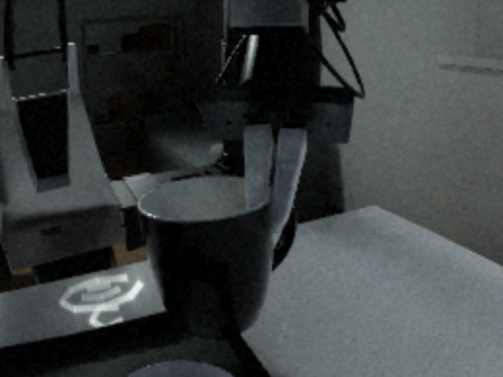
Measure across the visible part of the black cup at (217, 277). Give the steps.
Real span ≈ 12.2 cm
Endpoints: (217, 176), (217, 339)
Apparent span = 339 - 176 = 163 px
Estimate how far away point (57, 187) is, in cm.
50.0
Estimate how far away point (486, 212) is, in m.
1.321
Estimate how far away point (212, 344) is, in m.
0.302
